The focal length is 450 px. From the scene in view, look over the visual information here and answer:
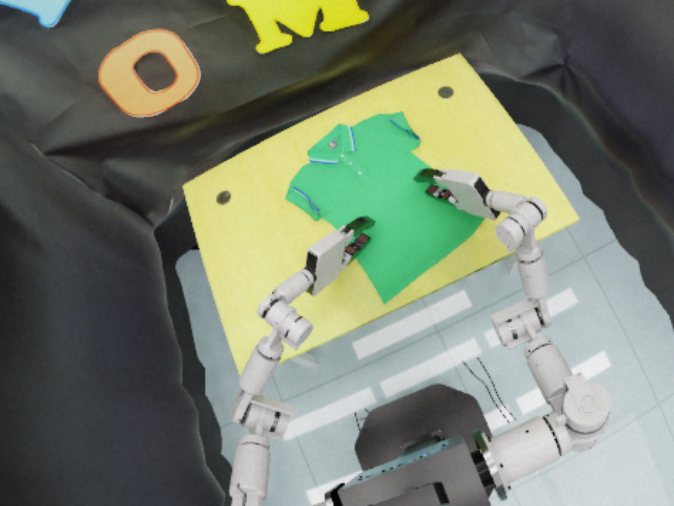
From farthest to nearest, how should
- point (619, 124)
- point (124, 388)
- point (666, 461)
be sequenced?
point (666, 461) → point (619, 124) → point (124, 388)

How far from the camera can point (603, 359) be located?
1.768 meters

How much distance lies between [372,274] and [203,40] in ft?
2.887

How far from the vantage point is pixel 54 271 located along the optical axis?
113.7 cm

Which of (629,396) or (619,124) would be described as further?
(629,396)

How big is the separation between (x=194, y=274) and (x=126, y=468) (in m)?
1.418

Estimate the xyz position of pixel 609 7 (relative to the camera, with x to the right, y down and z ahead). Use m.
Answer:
(0.819, -0.768, 1.075)

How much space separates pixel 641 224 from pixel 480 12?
113.2 centimetres

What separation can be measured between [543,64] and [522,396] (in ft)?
4.541

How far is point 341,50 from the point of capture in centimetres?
137.3

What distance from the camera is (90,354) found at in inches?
45.51

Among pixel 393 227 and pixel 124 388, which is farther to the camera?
pixel 393 227

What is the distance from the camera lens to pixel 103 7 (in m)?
1.000

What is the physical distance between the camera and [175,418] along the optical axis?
1303 mm

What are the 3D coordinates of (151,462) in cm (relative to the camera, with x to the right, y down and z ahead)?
(-54.9, 60.3, 115.1)

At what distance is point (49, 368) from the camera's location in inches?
38.32

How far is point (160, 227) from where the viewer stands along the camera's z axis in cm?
214.4

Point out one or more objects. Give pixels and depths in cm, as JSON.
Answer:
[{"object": "green polo shirt", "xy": [406, 250], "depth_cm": 137.6}]
